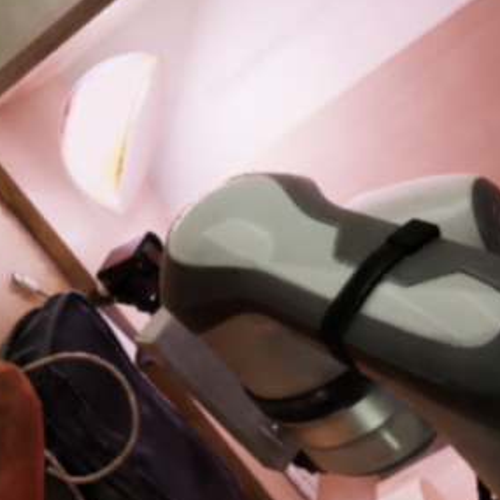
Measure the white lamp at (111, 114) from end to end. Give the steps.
Physical size ≈ 13.2 cm
Endpoints: (90, 199), (126, 54)
Apparent size = √((126 − 90)² + (199 − 54)²) = 149 px
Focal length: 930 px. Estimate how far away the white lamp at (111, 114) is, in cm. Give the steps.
Distance = focal length × physical size / apparent size = 930 × 13.2 / 149 = 82.4 cm
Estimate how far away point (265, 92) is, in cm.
99.3
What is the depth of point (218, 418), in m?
0.597
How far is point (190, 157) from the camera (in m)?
1.031
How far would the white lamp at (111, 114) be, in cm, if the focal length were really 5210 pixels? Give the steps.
Distance = focal length × physical size / apparent size = 5210 × 13.2 / 149 = 461.6 cm
